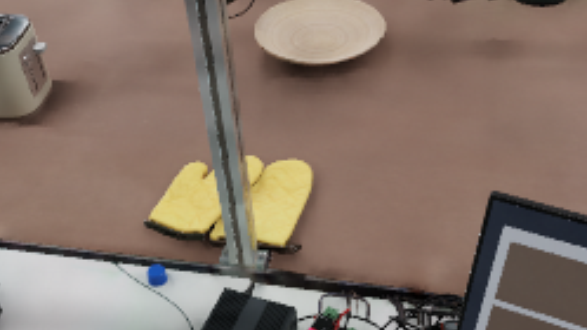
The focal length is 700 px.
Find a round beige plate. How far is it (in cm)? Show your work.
Location: (314, 29)
Edge pixels: (254, 30), (386, 30)
Size in the image = 386 - 254 = 132 px
Real size ≈ 30.2 cm
Distance = focal length × real size / size in the image = 700 × 30.2 / 132 = 160.2 cm
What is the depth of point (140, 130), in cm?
144.9
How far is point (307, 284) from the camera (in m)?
1.149
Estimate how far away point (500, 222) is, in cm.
67.1
